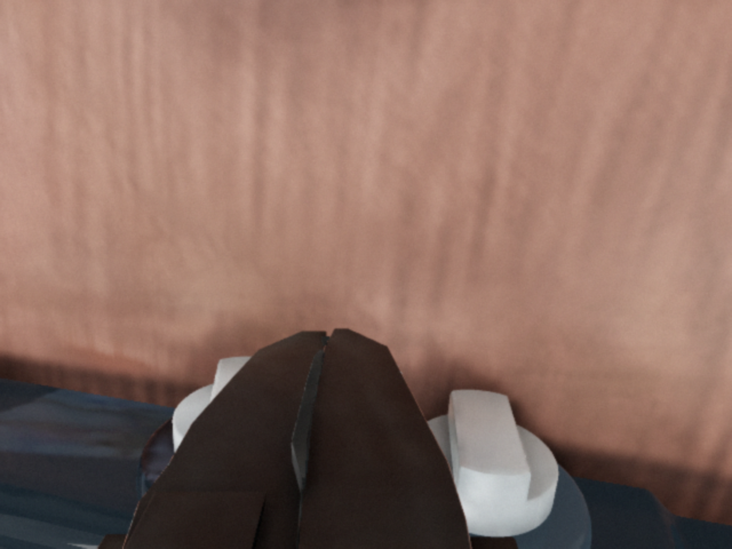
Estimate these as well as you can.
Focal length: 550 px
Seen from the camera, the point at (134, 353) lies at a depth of 13.5 cm.
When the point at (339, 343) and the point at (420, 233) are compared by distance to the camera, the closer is the point at (339, 343).
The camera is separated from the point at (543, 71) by 9.6 cm.
